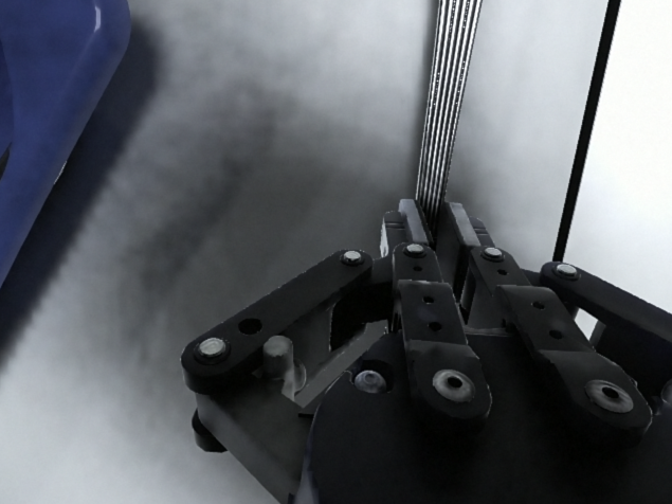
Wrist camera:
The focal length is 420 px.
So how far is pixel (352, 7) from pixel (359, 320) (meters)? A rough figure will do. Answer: About 0.12m.
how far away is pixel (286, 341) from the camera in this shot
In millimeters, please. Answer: About 87mm.
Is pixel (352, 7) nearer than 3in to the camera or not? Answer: No.
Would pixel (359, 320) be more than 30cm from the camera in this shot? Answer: No.
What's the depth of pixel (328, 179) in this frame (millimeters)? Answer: About 177mm.
